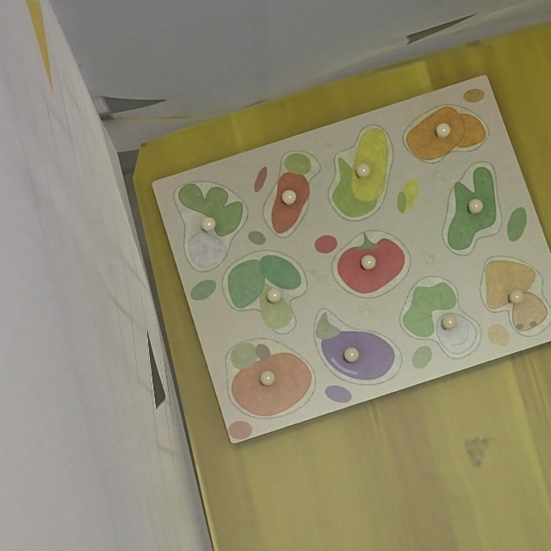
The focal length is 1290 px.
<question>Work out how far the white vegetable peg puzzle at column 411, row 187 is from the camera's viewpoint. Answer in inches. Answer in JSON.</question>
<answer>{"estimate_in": 41.9}</answer>
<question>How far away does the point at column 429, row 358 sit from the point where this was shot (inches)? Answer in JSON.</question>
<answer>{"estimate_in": 40.6}</answer>
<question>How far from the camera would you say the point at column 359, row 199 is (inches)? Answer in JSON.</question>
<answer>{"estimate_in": 41.8}</answer>
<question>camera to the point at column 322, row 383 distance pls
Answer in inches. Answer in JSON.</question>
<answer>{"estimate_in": 40.4}</answer>
